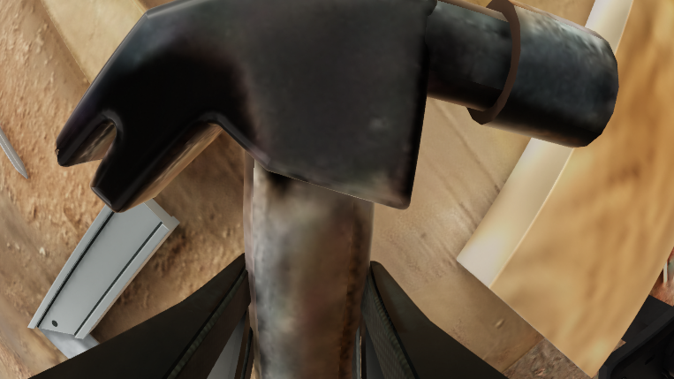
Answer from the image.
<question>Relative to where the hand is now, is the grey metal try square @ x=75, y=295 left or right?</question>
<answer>Relative to the gripper, the grey metal try square @ x=75, y=295 is on the left.</answer>
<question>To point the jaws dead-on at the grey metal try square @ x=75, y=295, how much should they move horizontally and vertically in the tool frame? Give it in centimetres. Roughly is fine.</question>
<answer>To center the grey metal try square @ x=75, y=295 on the tool axis, the gripper moves 16cm to the left and 10cm down.</answer>
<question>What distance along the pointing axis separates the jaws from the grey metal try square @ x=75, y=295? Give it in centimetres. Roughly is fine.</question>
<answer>For the fingertips to be even with the grey metal try square @ x=75, y=295, the arm must advance 6cm.</answer>
